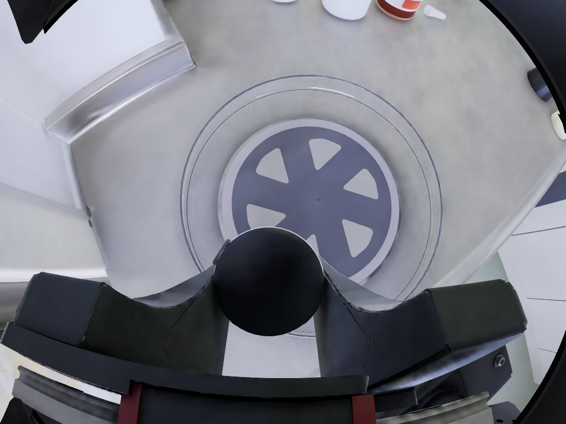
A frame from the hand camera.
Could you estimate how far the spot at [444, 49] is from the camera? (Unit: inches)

10.9 inches

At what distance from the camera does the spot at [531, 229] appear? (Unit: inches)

31.6 inches

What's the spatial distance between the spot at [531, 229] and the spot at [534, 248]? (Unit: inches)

3.7 inches

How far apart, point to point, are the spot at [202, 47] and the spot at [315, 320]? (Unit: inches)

11.2 inches

